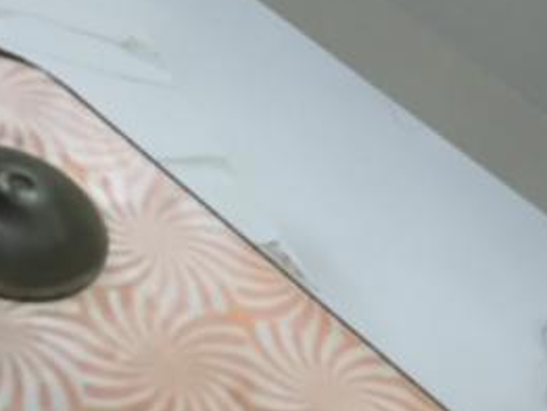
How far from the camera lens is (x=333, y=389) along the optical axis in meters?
0.187

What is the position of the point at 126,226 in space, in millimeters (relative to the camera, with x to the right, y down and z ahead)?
(-21, 3, 193)

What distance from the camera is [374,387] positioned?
0.626 ft

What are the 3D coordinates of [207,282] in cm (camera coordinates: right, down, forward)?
(-0.9, 1.1, 19.2)

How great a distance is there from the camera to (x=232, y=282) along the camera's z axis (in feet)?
0.637

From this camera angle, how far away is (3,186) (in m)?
0.179

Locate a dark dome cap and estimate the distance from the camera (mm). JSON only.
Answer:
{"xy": [40, 211], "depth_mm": 179}

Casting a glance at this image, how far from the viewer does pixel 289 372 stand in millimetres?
185

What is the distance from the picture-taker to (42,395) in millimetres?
162

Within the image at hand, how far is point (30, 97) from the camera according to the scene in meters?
0.206

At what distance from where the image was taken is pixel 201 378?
6.96 inches
